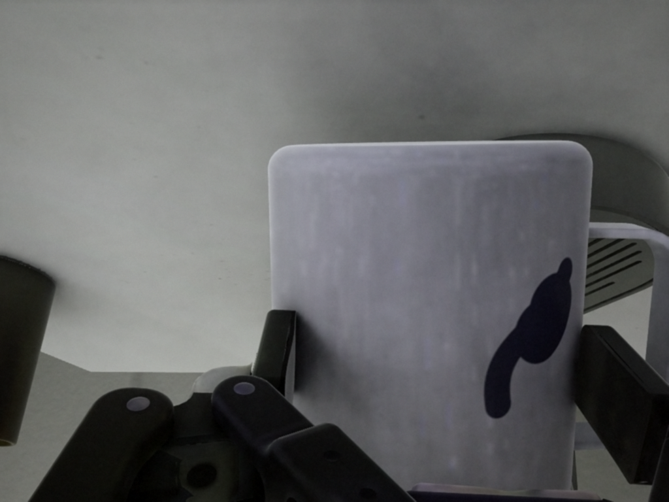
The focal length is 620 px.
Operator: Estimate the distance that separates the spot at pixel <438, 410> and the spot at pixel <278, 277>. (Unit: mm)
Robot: Estimated: 53 mm.
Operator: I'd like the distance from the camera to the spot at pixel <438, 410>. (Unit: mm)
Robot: About 142 mm from the camera.
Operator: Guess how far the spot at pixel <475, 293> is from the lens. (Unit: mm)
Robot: It's roughly 137 mm from the lens.
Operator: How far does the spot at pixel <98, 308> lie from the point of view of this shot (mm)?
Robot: It's 445 mm away.
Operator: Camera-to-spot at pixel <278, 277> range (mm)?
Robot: Maybe 163 mm.
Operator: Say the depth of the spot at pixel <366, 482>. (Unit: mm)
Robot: Looks like 86 mm.
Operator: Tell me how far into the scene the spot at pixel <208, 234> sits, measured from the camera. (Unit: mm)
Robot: It's 318 mm away.
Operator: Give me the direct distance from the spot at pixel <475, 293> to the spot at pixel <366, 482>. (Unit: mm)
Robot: About 61 mm, straight-line.
